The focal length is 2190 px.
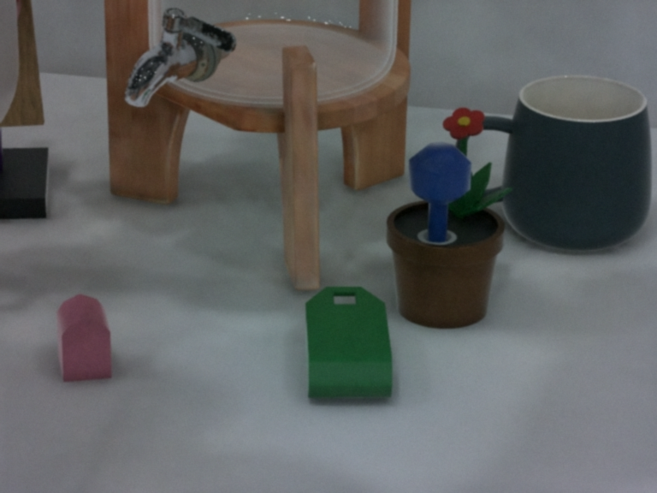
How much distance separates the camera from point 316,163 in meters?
1.246

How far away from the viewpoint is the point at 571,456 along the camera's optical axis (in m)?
1.114

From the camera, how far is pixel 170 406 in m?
1.154

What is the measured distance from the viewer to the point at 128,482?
108.4 centimetres

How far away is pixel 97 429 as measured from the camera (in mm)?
1131

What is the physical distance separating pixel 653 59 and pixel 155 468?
580 mm

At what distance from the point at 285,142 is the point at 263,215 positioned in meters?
0.120

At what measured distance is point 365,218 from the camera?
1375 millimetres

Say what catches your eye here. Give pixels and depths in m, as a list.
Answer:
- wooden dispenser stand (139,139): 1.375 m
- dark teal cup (576,188): 1.306 m
- pot (462,277): 1.222 m
- blue faceted bulb (440,186): 1.201 m
- green container (333,366): 1.149 m
- pink block (78,345): 1.167 m

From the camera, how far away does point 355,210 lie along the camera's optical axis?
1387mm

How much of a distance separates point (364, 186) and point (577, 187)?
0.165m

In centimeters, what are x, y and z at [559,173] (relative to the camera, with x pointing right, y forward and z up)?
(13.8, 130.6, 4.4)

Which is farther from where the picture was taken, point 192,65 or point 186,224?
point 186,224

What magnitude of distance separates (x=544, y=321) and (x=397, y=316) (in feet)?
0.276

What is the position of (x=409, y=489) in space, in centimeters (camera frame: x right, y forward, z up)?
(4.0, 108.3, -12.0)

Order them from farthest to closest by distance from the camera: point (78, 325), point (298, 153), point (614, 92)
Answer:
point (614, 92), point (298, 153), point (78, 325)

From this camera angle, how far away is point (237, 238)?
1346mm

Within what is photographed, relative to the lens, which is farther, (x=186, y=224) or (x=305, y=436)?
(x=186, y=224)
